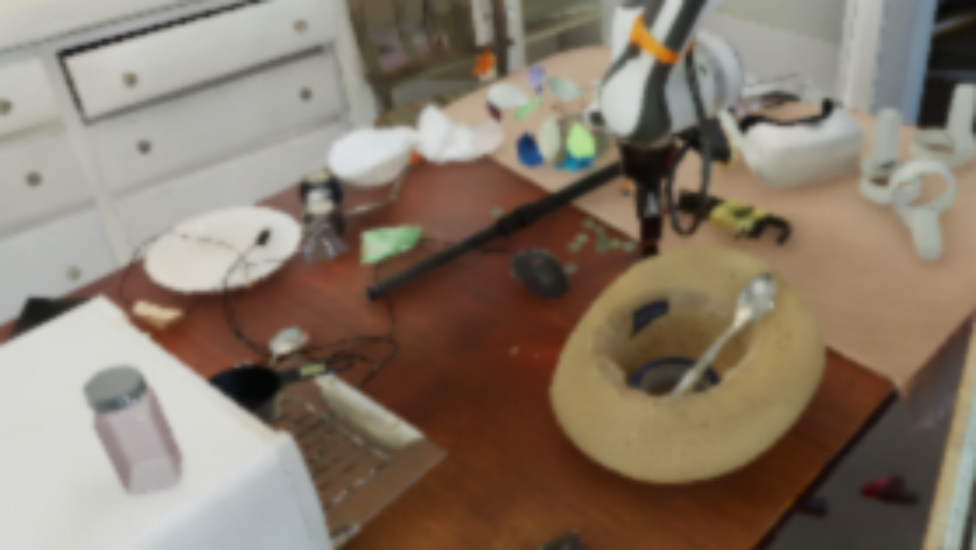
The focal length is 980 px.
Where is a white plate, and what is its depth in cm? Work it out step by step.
Pixel: (180, 275)
Opposite edges: (147, 266), (300, 235)
Apparent size = √((300 − 147)² + (266 − 235)²) = 156 px
Physical size ≈ 21.6 cm
Depth = focal length × physical size / apparent size = 980 × 21.6 / 156 = 135.7 cm
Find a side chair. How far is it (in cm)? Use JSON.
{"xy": [414, 68], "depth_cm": 267.8}
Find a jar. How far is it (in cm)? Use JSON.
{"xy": [131, 429], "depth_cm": 75.7}
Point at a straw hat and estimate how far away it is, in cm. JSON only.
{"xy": [694, 436], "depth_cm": 101.0}
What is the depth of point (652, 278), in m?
1.173
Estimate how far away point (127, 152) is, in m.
2.421
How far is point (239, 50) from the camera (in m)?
2.434
